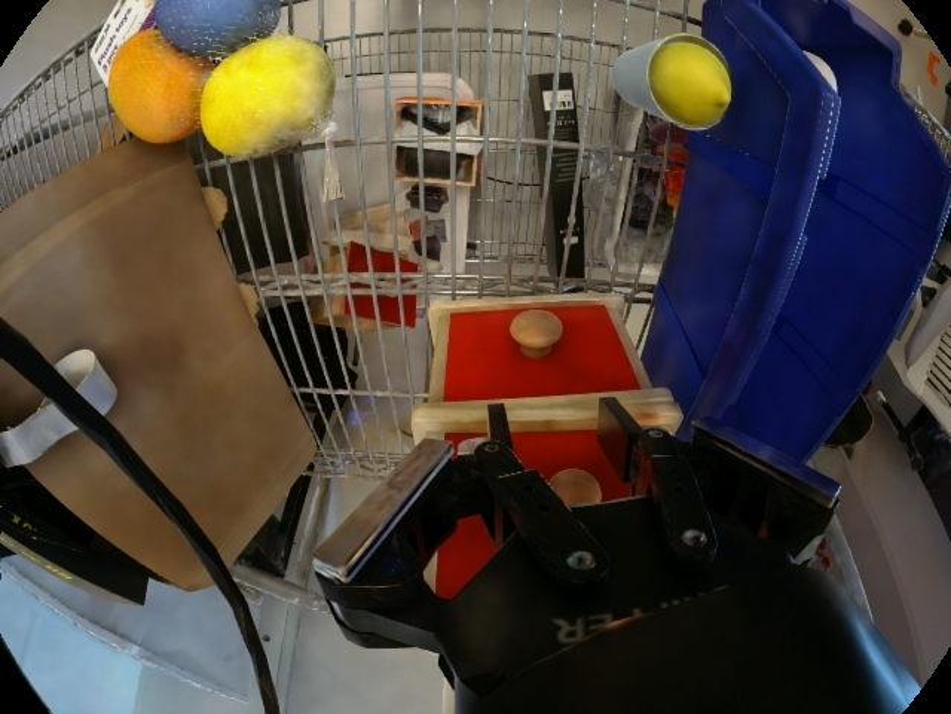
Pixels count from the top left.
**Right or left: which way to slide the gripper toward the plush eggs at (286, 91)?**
left

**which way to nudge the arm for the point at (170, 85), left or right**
left

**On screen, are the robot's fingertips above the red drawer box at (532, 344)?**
no

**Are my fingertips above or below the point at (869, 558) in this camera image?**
above

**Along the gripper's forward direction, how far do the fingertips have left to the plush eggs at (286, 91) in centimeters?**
1.7

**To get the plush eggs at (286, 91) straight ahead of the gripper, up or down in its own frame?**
up

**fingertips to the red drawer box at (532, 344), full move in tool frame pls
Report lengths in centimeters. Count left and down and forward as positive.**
[+0.0, -2.0, +6.1]

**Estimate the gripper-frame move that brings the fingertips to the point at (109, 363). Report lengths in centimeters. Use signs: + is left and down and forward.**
[+27.7, -2.2, +1.2]

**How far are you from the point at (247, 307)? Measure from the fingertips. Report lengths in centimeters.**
26.4

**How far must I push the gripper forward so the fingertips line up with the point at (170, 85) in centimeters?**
0.6

